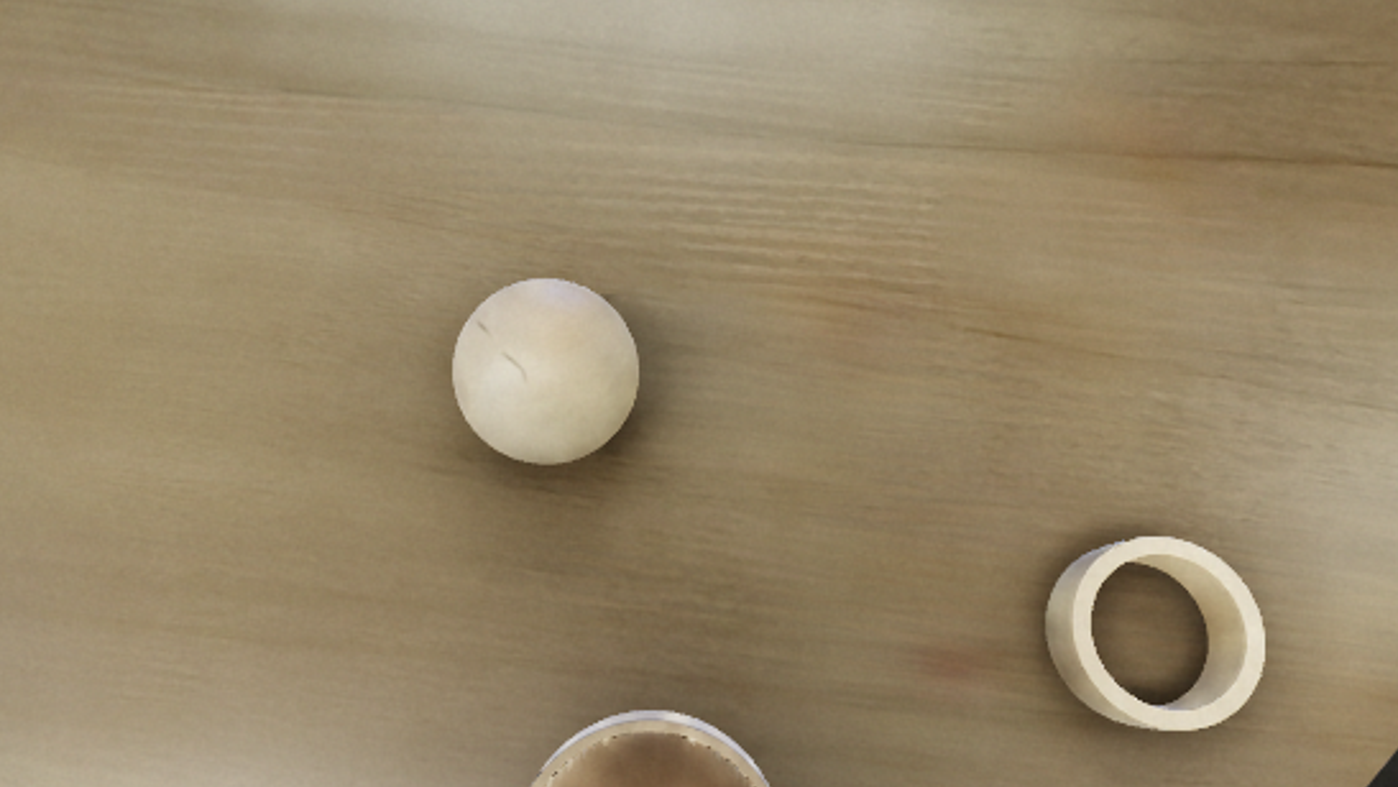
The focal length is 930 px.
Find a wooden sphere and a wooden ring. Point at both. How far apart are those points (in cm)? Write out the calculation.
Wooden sphere: pixel (535, 371), depth ≈ 18.7 cm
Wooden ring: pixel (1067, 622), depth ≈ 20.0 cm
Offset across the image ≈ 12.5 cm
Depth offset = 20.0 − 18.7 = 1.3 cm
Straight-line distance = √(offset across the image² + depth offset²) = √(12.5² + 1.3²) = 12.6 cm
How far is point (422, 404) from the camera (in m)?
0.228
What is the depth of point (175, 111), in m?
0.250
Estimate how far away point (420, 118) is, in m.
0.249
